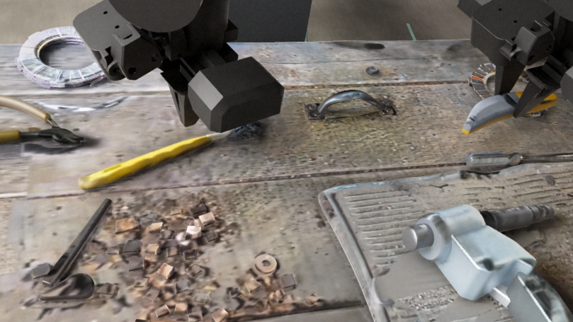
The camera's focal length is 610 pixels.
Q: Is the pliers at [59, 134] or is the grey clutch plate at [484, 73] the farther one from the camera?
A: The grey clutch plate
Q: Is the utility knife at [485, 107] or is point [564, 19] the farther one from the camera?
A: The utility knife at [485, 107]
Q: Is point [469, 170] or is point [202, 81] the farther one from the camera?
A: Point [469, 170]
